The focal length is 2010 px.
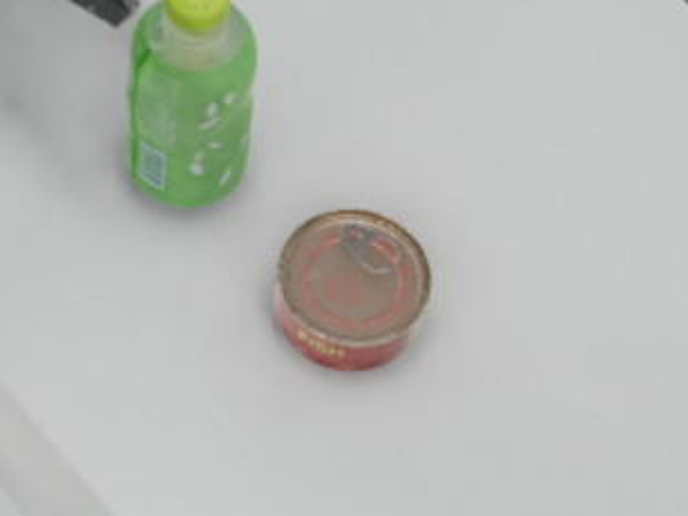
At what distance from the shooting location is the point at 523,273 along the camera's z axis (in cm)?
102.8

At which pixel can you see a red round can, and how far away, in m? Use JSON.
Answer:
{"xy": [356, 295], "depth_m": 0.979}

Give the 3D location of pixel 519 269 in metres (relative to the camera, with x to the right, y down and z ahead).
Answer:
(0.089, 0.006, 1.029)

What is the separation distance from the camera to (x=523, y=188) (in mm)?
1052

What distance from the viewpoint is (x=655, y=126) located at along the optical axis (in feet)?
3.540

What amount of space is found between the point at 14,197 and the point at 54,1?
125 millimetres

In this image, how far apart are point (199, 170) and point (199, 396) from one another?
0.111m

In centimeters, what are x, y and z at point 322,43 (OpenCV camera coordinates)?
(-1.1, -11.6, 108.4)

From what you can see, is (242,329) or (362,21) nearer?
(242,329)

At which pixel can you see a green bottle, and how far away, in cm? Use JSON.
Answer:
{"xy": [166, 130], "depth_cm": 95.8}

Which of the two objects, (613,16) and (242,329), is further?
(613,16)

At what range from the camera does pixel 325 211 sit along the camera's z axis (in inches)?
40.70

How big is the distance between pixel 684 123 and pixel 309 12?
0.210 m

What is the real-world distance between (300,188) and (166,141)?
98mm

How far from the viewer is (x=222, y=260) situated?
1014mm

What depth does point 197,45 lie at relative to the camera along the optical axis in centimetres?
92.0

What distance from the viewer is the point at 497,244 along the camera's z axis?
103.4 centimetres

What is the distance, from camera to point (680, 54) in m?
1.103

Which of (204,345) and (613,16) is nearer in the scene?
(204,345)
